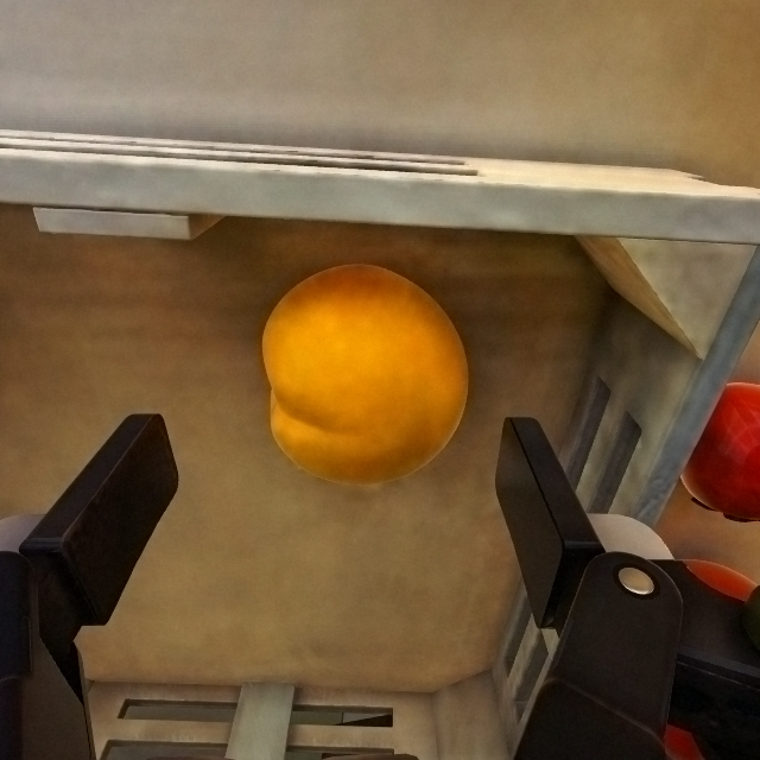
range to pixel [656, 172]: 12.5 centimetres
in-plane offset from the gripper axis to pixel [502, 720]: Right: 7.5 centimetres and down: 20.6 centimetres
pixel [697, 552] horizontal side vs hand: Right
